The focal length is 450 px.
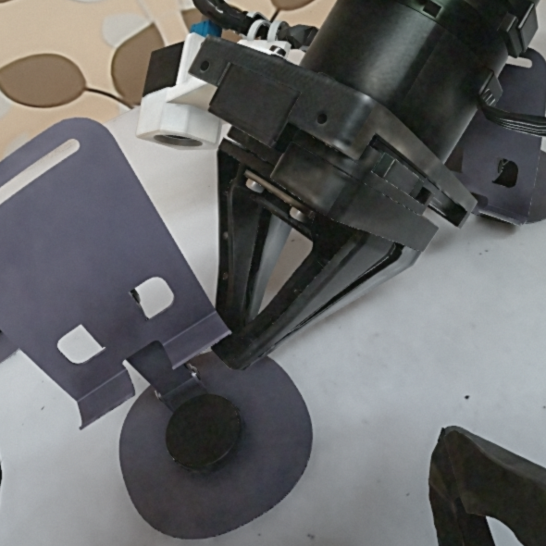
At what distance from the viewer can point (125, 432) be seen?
184mm

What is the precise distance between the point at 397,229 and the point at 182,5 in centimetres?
45.9

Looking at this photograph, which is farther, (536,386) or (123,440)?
(123,440)

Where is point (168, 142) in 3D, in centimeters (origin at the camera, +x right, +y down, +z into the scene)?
(-4.9, -6.4, 20.9)

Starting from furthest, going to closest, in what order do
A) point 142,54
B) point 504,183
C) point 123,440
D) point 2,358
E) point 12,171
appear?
point 142,54, point 2,358, point 504,183, point 123,440, point 12,171

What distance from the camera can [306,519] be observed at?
5.55 inches

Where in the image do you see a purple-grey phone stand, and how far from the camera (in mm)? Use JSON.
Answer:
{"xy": [18, 262], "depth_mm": 109}

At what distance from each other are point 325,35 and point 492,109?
0.172 ft

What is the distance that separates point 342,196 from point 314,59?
5.5 cm

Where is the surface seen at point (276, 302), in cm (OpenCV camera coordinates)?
(0.1, 0.9, 14.6)

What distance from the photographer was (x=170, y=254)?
0.132 meters

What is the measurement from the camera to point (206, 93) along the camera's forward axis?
0.169 meters

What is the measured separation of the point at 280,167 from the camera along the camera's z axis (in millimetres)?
105

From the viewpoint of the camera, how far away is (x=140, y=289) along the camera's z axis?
252 mm

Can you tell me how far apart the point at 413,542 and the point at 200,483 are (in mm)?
83

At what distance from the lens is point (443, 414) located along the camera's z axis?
0.509 ft

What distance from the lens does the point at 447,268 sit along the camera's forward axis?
0.665 feet
